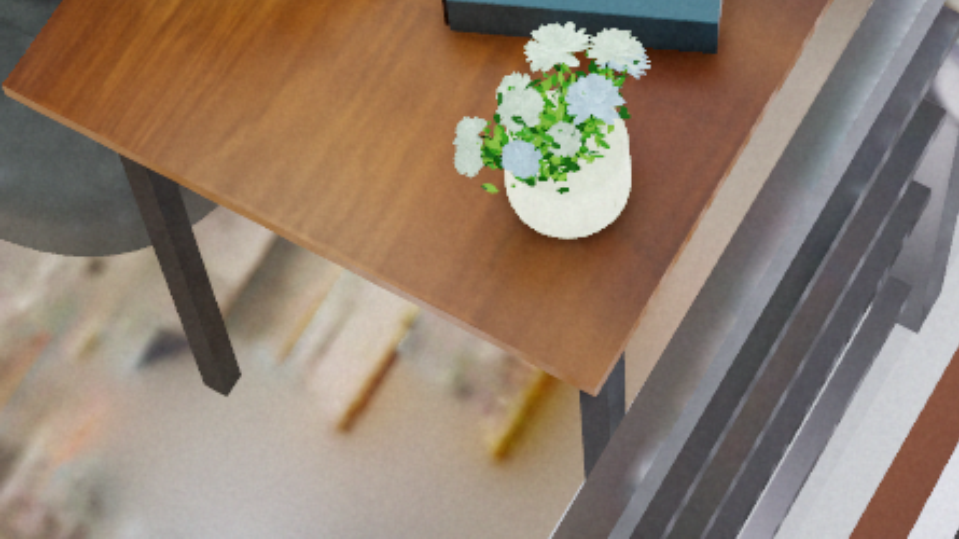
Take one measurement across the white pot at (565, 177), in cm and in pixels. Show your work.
Actual size ~ 18.0 cm
Edge pixels: (531, 226), (565, 23)
Apparent size = sqrt((565 - 531)**2 + (226 - 23)**2) = 206 px
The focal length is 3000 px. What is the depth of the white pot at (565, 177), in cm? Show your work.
Distance = focal length * actual size / apparent size = 3000 * 18.0 / 206 = 262.1 cm
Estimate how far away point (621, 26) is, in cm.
260.0
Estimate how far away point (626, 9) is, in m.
2.581
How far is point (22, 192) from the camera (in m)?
3.165
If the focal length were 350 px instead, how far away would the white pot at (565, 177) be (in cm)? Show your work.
Distance = focal length * actual size / apparent size = 350 * 18.0 / 206 = 30.6 cm
